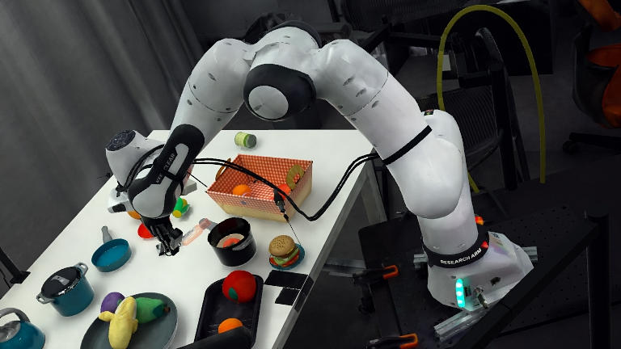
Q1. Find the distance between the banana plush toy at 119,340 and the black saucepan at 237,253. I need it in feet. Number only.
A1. 1.2

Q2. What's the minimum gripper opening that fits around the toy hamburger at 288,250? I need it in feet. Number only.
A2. 0.3

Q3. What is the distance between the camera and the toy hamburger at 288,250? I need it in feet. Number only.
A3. 5.3

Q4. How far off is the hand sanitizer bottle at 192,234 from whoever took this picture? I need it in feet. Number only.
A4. 5.3

